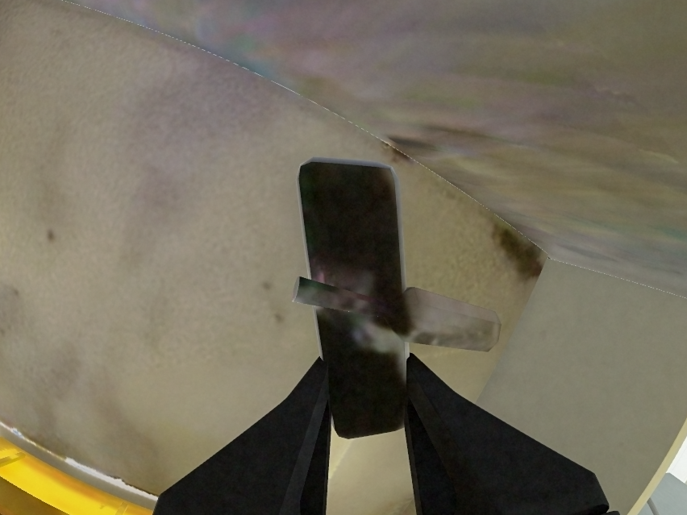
camera range to the black rectangular case at (365, 381) (mm) = 102
camera range to point (616, 252) (mm) = 97
camera range to point (173, 181) (mm) = 116
camera range to point (611, 472) (mm) = 79
